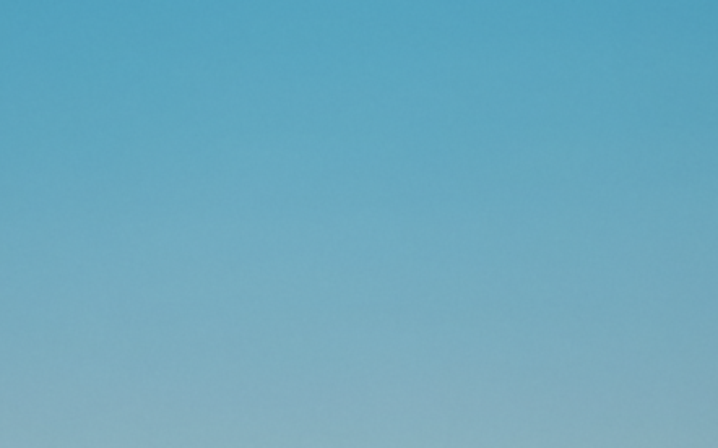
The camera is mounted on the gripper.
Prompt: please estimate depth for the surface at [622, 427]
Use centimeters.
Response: 3

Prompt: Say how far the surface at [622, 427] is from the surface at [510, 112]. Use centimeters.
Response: 1

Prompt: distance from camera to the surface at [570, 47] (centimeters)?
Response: 2

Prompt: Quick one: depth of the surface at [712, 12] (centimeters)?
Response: 2

